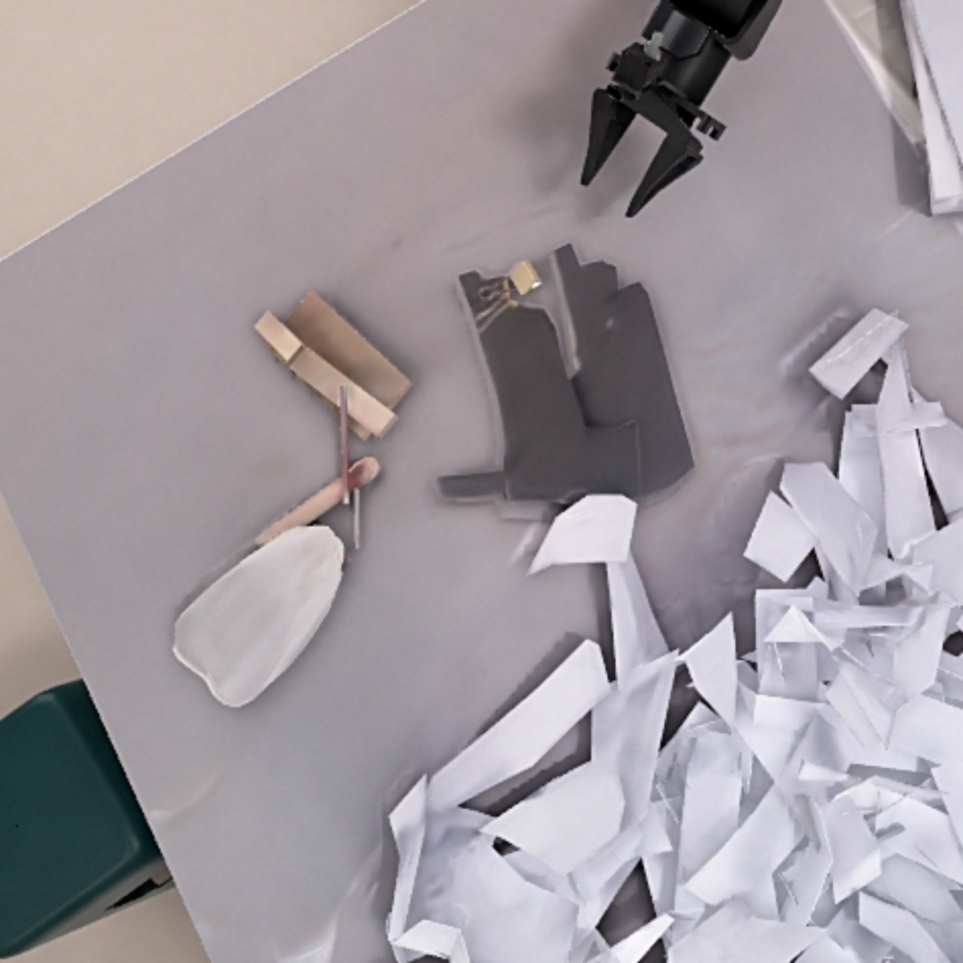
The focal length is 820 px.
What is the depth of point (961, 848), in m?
0.65
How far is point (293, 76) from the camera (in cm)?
166.4
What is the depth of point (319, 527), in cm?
79.6
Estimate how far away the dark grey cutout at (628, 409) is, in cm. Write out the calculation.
Real span ≈ 23.9 cm
Edge pixels: (589, 264), (652, 494)
Apparent span = √((652 − 589)² + (494 − 264)²) = 238 px
Distance = focal length × real span / apparent span = 820 × 23.9 / 238 = 82.3 cm
